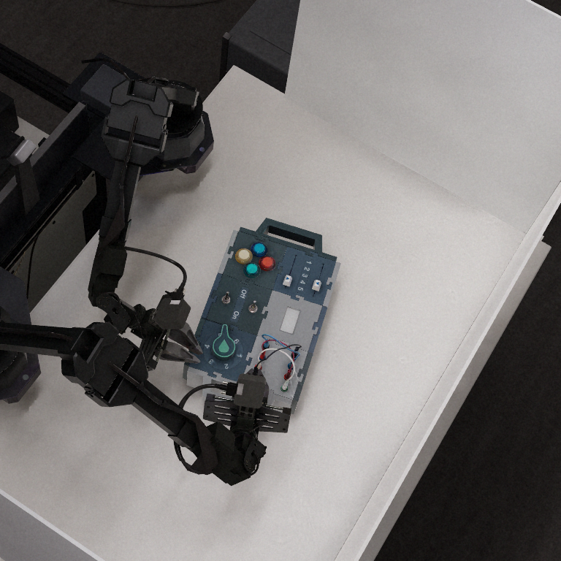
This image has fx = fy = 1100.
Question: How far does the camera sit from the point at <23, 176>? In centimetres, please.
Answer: Approx. 198 cm

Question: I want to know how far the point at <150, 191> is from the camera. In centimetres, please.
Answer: Approx. 226 cm

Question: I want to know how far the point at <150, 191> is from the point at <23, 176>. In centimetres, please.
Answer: Approx. 34 cm

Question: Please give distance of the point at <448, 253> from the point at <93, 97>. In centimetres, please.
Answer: Approx. 79 cm

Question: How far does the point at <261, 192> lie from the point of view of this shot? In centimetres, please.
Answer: Approx. 229 cm

